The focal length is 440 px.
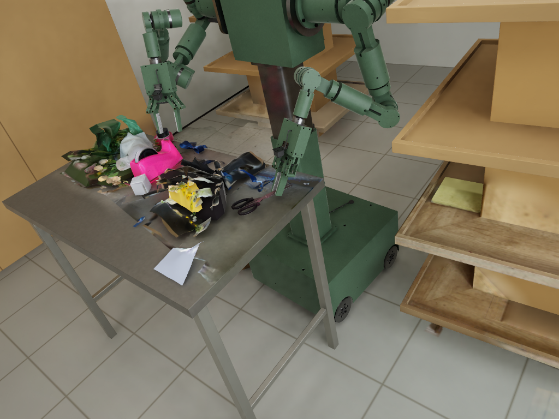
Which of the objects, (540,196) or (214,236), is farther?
(540,196)

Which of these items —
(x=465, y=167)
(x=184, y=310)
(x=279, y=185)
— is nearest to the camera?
(x=184, y=310)

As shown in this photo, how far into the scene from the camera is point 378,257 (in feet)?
6.907

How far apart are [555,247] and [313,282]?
903 millimetres

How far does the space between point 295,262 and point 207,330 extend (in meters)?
0.816

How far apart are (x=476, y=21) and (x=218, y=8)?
3.000 ft

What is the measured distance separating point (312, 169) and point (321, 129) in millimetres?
1354

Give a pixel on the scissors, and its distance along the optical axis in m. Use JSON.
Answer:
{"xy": [250, 203], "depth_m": 1.317}

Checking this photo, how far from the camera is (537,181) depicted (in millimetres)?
1364

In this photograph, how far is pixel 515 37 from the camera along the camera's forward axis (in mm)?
1166

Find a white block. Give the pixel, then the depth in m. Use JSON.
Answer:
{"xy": [141, 187], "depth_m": 1.539}

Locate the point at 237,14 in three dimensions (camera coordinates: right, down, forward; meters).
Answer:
(-0.145, -0.670, 1.495)

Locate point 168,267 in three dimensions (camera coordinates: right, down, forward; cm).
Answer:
(-30.5, 15.9, 120.2)

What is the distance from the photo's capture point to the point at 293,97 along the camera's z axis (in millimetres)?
1625

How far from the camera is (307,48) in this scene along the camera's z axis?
147.8 cm

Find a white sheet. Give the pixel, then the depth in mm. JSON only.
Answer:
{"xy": [177, 262], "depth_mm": 1196}

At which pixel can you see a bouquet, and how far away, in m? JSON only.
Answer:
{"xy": [188, 208], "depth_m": 1.345}

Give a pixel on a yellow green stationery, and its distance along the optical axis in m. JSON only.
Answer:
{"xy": [471, 197], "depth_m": 1.635}

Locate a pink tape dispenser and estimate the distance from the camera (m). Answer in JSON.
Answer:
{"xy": [168, 150], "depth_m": 1.667}

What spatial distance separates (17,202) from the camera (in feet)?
5.549

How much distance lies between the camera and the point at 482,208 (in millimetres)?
1537

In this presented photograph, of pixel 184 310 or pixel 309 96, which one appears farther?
pixel 309 96

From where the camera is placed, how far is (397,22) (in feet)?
3.599
